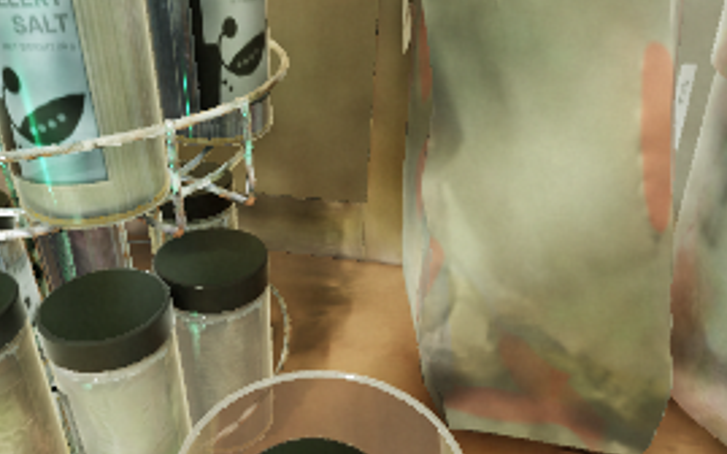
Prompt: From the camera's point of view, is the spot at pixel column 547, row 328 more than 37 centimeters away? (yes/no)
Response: no

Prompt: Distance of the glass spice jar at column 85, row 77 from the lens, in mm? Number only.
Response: 142

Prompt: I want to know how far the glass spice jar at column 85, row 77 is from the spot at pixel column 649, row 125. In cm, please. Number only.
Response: 18.0

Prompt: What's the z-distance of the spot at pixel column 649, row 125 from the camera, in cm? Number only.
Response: 21.4

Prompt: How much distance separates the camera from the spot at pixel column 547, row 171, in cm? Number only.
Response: 23.3

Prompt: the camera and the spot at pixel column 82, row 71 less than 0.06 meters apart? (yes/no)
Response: no

